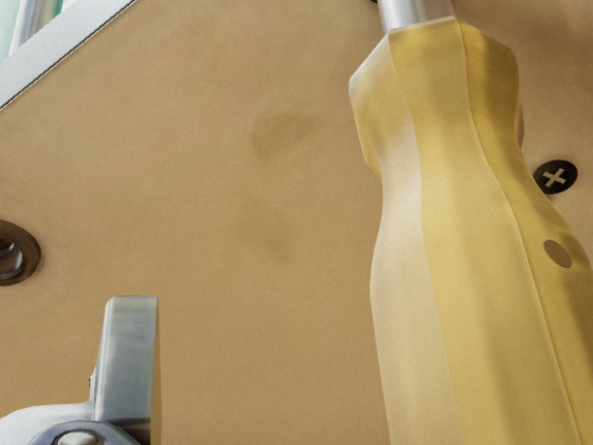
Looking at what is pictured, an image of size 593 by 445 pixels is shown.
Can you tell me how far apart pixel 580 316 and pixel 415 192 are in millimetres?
37

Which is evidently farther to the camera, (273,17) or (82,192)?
(82,192)

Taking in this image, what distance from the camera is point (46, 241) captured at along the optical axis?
33.4 centimetres

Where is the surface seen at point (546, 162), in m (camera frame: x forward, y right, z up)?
(0.324, 0.070, 0.017)

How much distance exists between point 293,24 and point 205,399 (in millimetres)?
154

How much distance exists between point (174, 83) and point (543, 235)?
0.140 meters

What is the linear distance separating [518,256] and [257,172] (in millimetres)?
153

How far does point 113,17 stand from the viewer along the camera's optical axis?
283mm

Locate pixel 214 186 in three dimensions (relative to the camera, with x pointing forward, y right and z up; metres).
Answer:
(0.323, -0.023, 0.010)

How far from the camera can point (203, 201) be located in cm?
32.7

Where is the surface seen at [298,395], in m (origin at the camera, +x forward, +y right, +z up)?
(0.391, 0.001, -0.059)

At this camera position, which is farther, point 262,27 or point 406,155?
point 262,27

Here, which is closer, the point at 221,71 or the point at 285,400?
the point at 221,71

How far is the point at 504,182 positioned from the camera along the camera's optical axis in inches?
7.59

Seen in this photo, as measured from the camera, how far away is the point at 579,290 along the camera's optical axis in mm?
177

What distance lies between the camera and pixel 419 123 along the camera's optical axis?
0.690 feet

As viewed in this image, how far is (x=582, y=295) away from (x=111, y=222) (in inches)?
7.18

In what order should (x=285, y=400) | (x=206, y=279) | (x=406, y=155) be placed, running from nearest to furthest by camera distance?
1. (x=406, y=155)
2. (x=206, y=279)
3. (x=285, y=400)

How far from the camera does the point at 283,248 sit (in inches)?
13.45

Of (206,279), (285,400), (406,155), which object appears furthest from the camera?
(285,400)

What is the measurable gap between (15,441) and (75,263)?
22.0 centimetres

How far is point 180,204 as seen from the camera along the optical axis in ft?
1.073

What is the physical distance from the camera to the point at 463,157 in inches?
7.87
